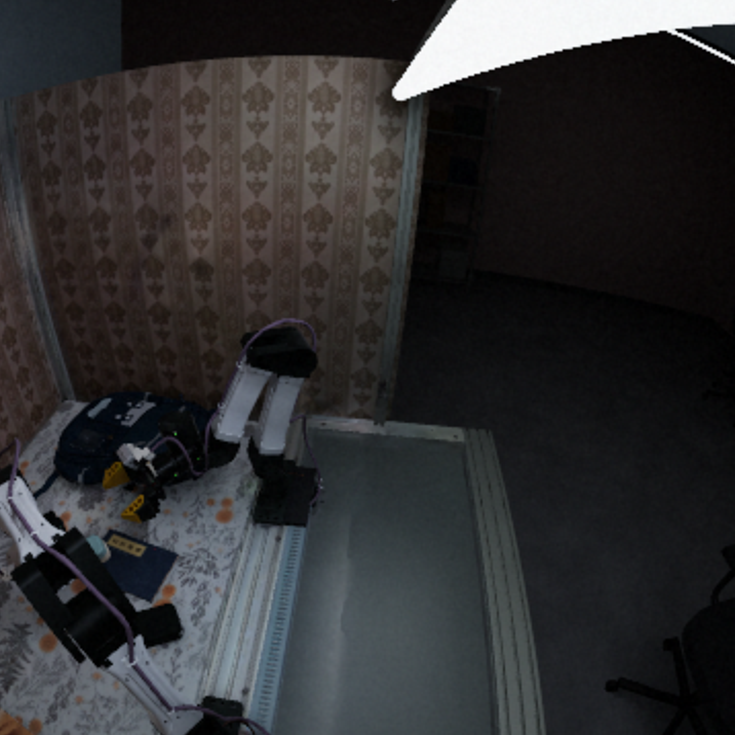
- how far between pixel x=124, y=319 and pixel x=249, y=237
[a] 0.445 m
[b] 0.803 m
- [a] 0.445 m
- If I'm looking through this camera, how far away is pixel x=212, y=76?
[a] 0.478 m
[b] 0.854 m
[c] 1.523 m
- [b] 0.854 m
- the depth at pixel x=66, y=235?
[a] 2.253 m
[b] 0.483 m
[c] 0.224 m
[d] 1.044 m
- [d] 1.044 m
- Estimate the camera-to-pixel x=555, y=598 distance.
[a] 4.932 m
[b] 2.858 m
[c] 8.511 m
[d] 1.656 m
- [d] 1.656 m
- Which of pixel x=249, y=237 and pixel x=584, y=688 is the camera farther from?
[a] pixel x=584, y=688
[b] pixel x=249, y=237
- [a] pixel x=584, y=688
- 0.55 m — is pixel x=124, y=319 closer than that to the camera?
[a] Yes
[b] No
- [b] No
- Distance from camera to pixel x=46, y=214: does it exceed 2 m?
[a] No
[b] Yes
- [a] No
